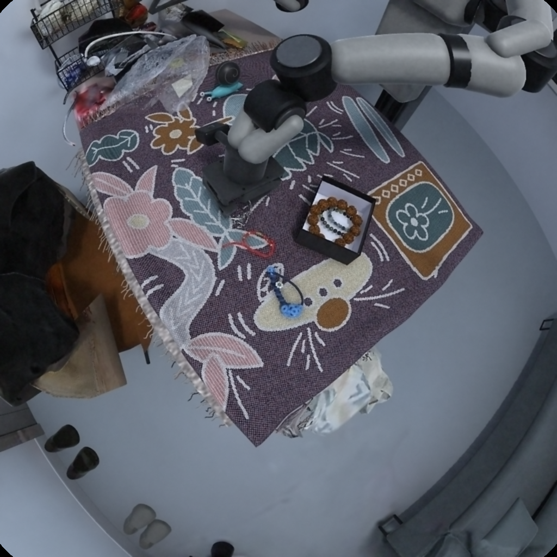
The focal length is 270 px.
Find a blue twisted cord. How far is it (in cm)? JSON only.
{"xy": [289, 310], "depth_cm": 40.7}
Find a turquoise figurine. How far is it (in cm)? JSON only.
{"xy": [230, 81], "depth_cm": 47.0}
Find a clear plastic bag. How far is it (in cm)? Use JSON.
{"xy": [179, 72], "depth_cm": 44.9}
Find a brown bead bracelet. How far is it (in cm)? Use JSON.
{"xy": [320, 204], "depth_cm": 44.7}
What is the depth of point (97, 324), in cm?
48.7
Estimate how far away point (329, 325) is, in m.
0.43
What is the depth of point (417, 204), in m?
0.51
